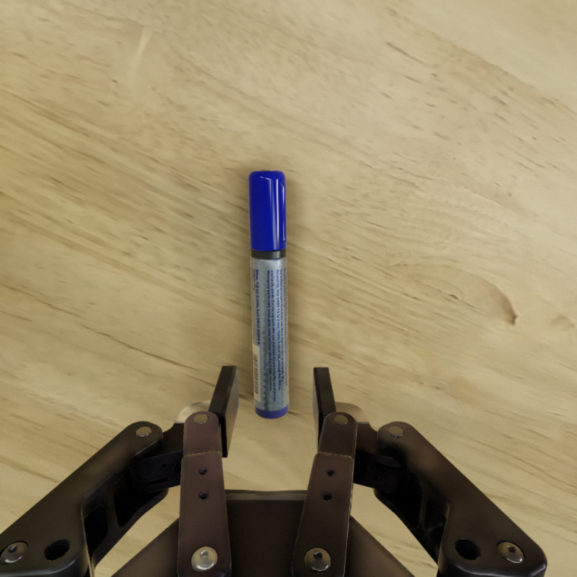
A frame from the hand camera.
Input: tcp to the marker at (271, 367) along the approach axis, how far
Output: 1.6cm.
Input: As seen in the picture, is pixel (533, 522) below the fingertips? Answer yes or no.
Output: Yes.
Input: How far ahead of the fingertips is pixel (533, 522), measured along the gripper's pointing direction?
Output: 2.9cm.
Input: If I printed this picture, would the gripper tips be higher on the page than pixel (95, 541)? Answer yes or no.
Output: Yes.
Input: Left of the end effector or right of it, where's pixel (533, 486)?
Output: Right.
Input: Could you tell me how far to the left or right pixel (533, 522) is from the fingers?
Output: 16.0cm to the right.
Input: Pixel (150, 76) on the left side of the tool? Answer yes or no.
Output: Yes.
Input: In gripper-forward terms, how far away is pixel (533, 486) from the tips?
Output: 3.0cm.
